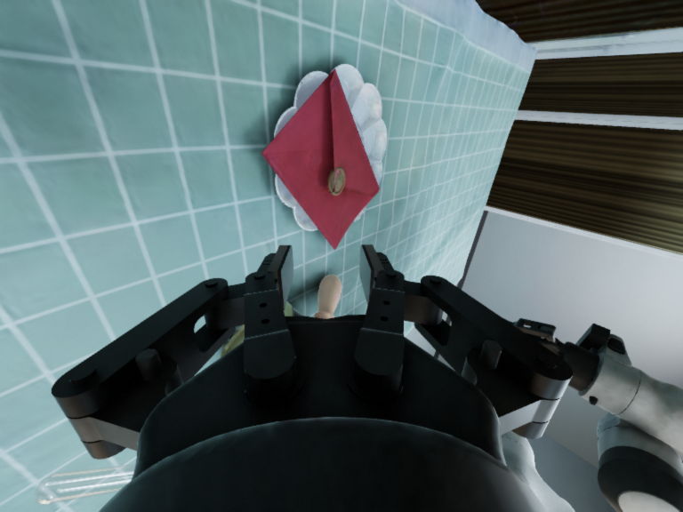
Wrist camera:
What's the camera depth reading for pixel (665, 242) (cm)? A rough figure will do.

109 centimeters

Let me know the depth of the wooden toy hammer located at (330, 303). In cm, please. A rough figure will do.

34 centimeters

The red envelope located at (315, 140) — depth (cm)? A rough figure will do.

26 centimeters

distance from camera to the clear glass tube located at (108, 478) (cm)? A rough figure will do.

24 centimeters

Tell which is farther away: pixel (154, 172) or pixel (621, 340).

Pixel (621, 340)

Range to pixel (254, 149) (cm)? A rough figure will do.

24 centimeters

